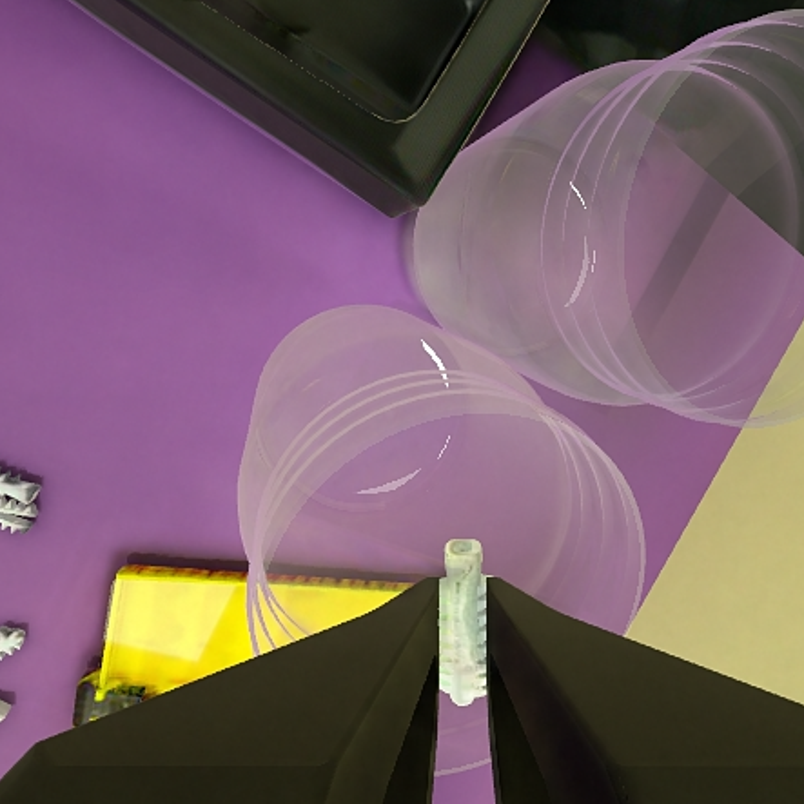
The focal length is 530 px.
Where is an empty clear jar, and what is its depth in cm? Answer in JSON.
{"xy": [637, 254], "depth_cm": 22.2}
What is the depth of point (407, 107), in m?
0.21
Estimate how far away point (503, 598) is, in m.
0.08
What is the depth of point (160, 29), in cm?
16.1
